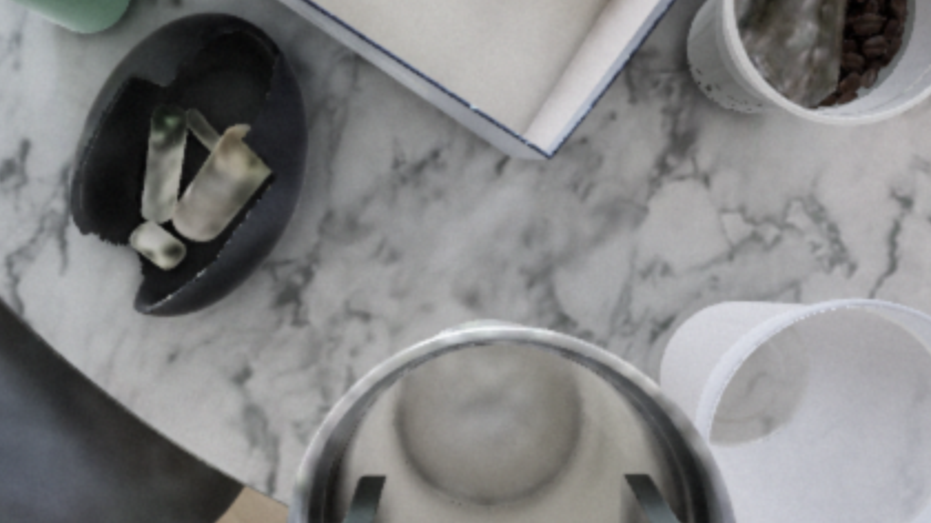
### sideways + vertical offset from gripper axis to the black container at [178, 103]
Left by 15.9 centimeters / up by 12.4 centimeters

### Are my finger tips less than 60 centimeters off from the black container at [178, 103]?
Yep

